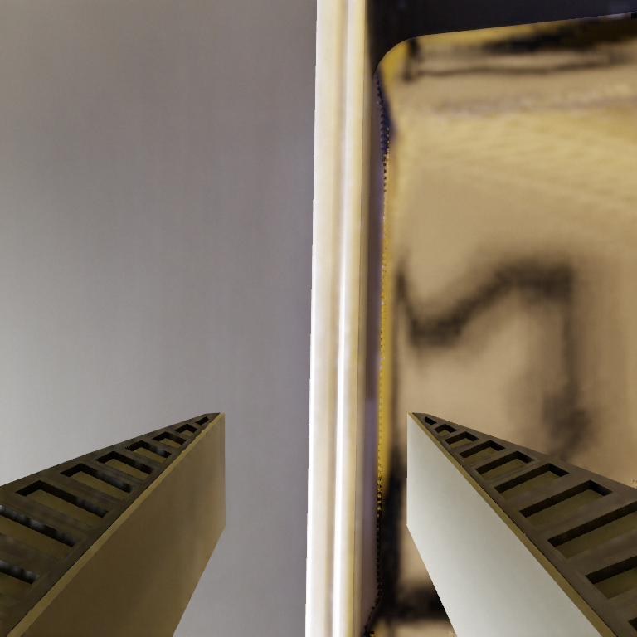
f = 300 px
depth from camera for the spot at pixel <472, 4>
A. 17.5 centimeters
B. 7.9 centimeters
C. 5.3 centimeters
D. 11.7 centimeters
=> D
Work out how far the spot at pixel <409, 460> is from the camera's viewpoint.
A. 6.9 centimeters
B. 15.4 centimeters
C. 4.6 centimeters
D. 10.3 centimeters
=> A
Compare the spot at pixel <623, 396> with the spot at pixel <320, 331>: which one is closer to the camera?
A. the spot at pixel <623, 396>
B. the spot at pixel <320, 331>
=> B
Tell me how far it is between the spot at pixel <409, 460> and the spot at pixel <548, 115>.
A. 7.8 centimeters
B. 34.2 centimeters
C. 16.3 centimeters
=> C
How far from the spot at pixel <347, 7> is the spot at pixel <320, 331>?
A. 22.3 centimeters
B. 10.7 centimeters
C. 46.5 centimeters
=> B
